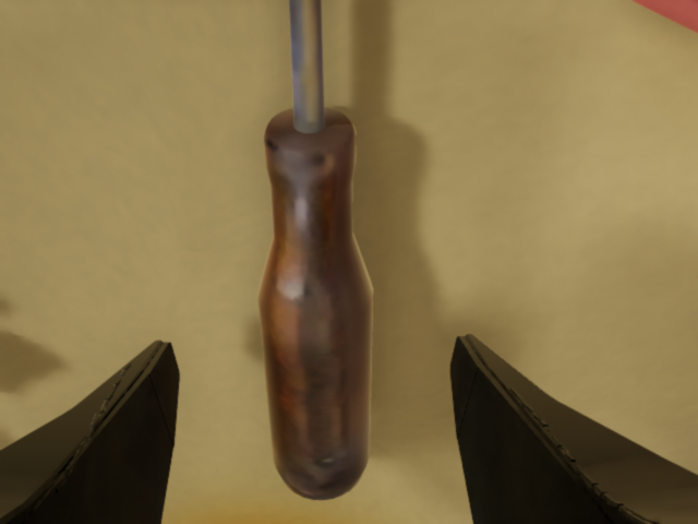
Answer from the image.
Looking through the camera, the brown screwdriver seen at <325, 317> is about 5.5 in away.
Between pixel <266, 264> and pixel <649, 488>, the lens is nearest to pixel <649, 488>.
Depth comparison of pixel <611, 477> and pixel <349, 216>: the farther is pixel <349, 216>.
From the lens, pixel <478, 431> is about 5.2 in away.
The range from the camera to pixel <320, 234> is 5.3 in.
The estimated depth of pixel <146, 388> from the camera is 5.0 in.
The real-world distance between pixel <320, 234> and the brown screwdriver seen at <325, 317> is approximately 0.6 in.
